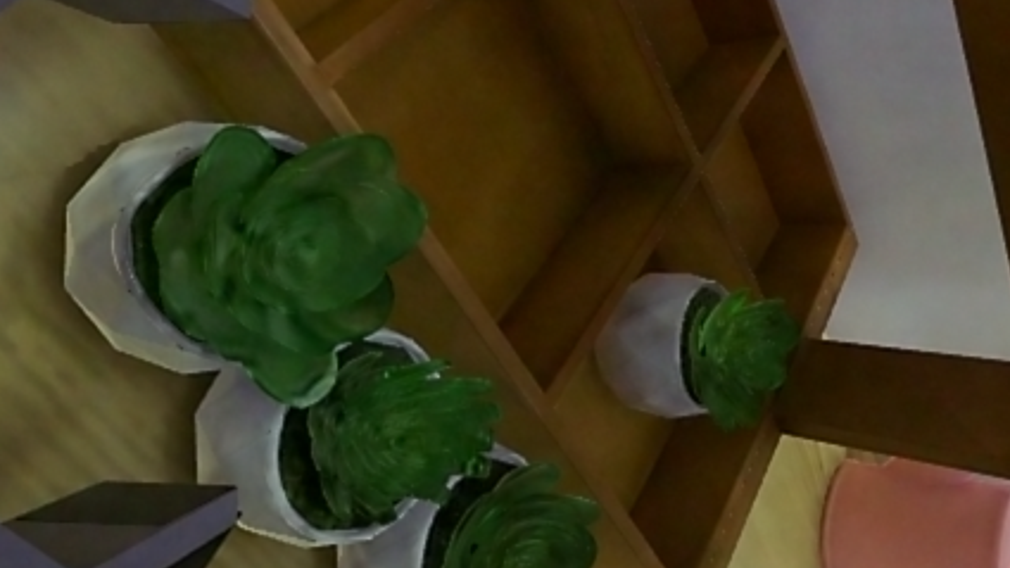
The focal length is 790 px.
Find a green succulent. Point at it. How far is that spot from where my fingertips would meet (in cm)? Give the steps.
Where the fingertips would meet: pixel (216, 249), depth ≈ 15.8 cm
Green succulent: pixel (685, 367), depth ≈ 33.6 cm
Forward = object depth - fingertip depth = 33.6 - 15.8 = 17.8 cm
Right of the fingertips ≈ 11.1 cm
Down from the fingertips ≈ 6.1 cm
Total distance = √(forward² + right² + down²) = √(17.8² + 11.1² + 6.1²) = 21.8 cm
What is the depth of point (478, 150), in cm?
30.5
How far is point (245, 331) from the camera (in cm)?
18.6
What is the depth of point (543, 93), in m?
0.334
